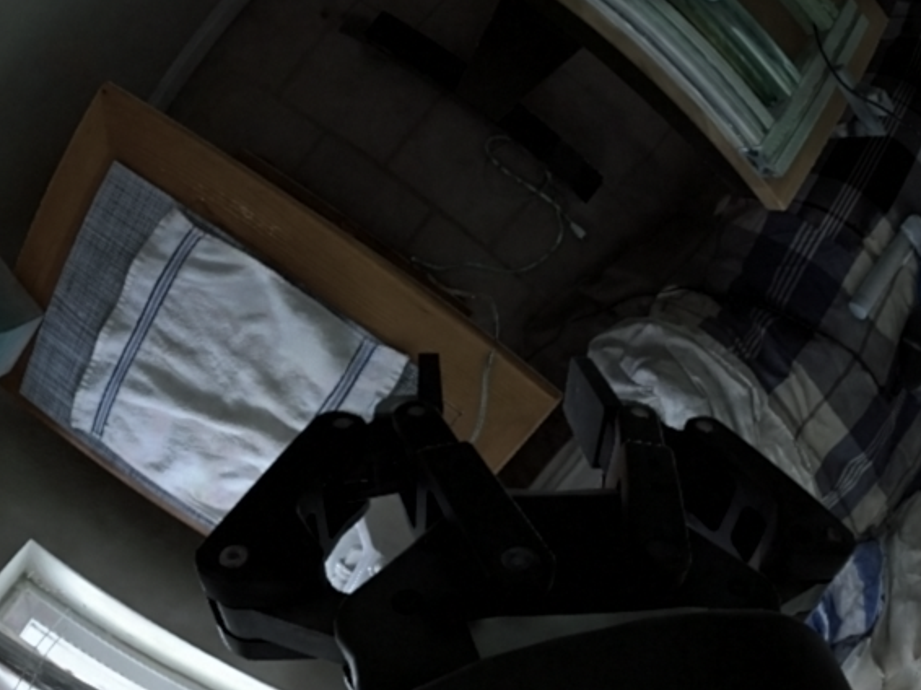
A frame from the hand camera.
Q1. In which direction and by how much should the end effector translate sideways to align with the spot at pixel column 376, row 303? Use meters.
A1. left: 0.079

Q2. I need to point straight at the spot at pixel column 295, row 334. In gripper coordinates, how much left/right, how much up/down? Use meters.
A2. left: 0.162; down: 0.106

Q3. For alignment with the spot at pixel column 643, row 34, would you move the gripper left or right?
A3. right

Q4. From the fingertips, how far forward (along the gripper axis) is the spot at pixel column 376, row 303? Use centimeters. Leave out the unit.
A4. 34.6

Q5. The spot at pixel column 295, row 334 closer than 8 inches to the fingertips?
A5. no

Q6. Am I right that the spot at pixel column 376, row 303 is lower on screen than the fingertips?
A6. no

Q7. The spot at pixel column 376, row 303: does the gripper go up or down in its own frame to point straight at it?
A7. down

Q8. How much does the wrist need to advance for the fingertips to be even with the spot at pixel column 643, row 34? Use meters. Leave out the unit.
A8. 0.292

